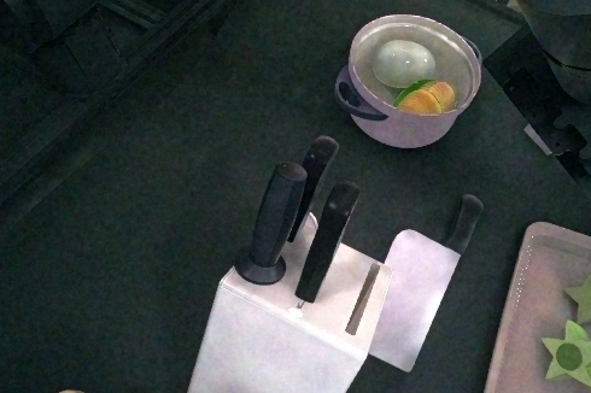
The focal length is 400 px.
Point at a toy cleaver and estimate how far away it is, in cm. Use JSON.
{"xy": [416, 258], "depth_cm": 32.7}
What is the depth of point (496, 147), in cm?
39.0
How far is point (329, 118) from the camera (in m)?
0.380
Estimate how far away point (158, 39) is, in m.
0.370
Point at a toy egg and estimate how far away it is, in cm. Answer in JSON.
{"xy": [387, 66], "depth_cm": 37.0}
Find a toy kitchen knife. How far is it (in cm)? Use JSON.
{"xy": [323, 246], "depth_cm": 15.8}
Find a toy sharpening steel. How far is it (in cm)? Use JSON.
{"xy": [279, 224], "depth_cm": 16.0}
